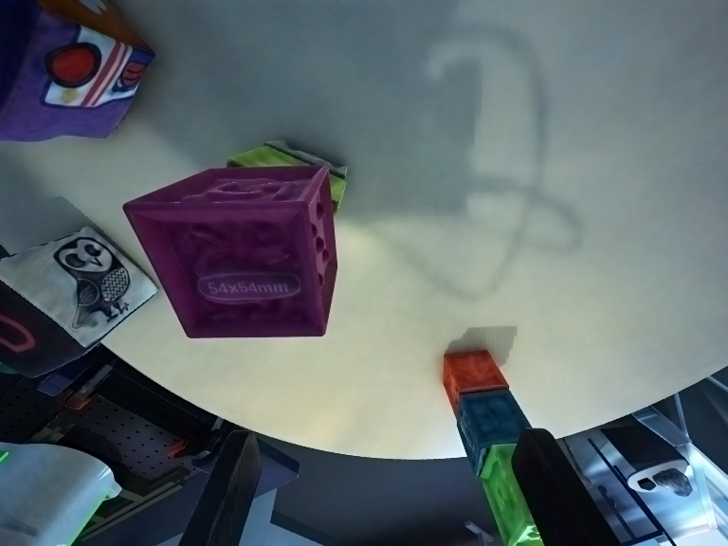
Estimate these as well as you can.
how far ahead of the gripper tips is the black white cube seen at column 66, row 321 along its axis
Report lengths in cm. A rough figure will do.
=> Estimated 9 centimetres.
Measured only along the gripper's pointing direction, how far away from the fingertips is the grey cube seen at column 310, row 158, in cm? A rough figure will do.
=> 14 centimetres along the approach axis.
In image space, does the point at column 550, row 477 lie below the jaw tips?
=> Yes.
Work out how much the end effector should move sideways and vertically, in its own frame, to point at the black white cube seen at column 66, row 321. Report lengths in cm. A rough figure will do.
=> Aligning the claw with the black white cube seen at column 66, row 321 in the end effector's frame takes 23 centimetres to the left and 3 centimetres down.
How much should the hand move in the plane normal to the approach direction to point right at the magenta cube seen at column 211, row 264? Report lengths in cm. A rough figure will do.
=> Shift 6 centimetres to the left and 5 centimetres up.
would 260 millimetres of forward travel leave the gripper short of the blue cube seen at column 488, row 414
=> no
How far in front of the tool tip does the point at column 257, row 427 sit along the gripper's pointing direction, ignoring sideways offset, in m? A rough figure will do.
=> Close to 0.18 metres.
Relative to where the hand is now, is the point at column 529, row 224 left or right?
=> The point at column 529, row 224? right.
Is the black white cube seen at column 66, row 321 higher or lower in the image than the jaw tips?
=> The black white cube seen at column 66, row 321 is higher in the image.
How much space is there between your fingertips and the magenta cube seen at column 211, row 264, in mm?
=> It's 82 millimetres.
